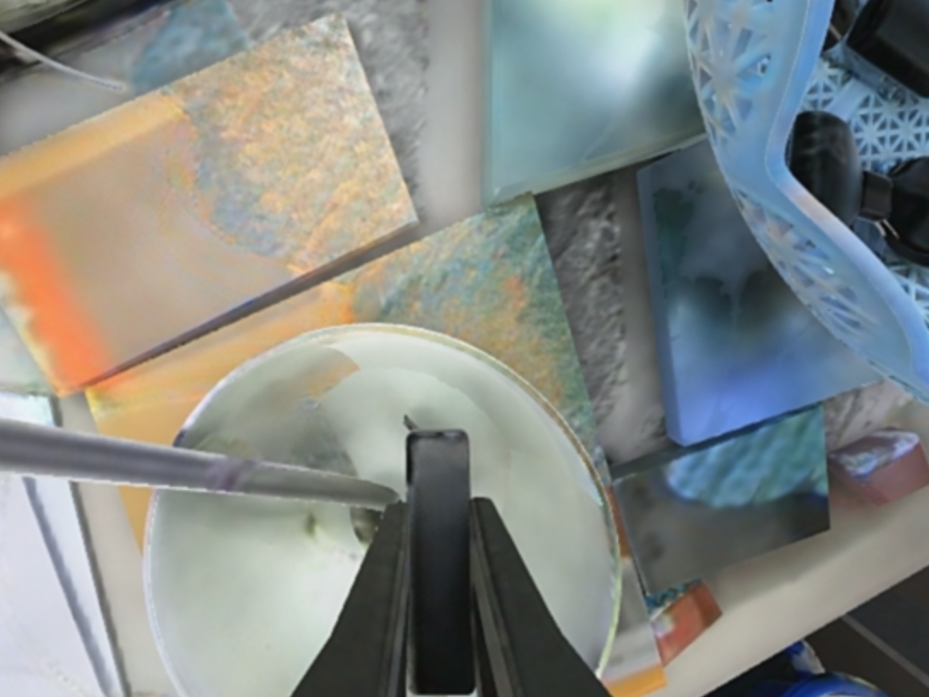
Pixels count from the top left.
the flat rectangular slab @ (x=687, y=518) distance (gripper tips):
11.2 cm
